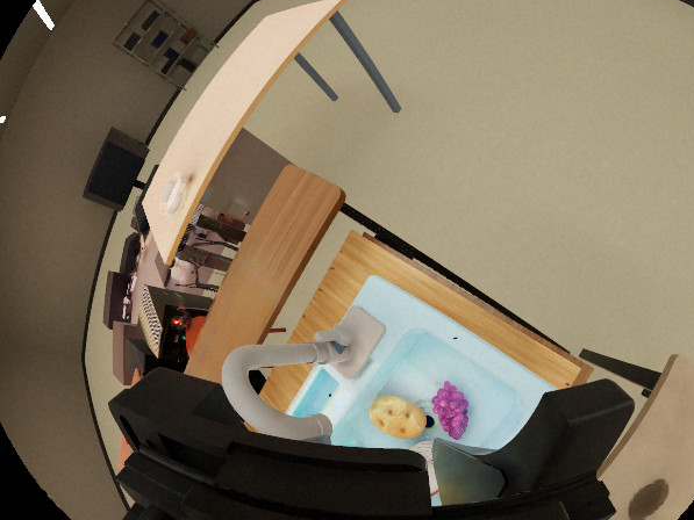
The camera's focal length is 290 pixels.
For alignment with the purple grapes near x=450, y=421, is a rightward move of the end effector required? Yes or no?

Yes.

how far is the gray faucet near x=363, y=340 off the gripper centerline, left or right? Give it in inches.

1.0 to the left

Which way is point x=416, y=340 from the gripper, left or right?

right

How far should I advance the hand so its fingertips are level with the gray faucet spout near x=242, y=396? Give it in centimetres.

1.3

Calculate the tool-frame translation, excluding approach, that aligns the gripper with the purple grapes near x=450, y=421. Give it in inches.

3.0 to the right; 4.6 down

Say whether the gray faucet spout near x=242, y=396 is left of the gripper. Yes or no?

Yes.

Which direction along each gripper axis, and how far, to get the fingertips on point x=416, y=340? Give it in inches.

1.5 to the right; 2.0 down; 8.3 forward

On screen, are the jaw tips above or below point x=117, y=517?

Above.

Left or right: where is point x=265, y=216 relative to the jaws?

left

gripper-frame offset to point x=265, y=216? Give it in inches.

7.5 to the left; 3.8 up; 12.2 forward

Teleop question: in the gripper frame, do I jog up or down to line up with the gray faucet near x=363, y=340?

down

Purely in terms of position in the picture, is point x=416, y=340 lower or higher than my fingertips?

Higher.

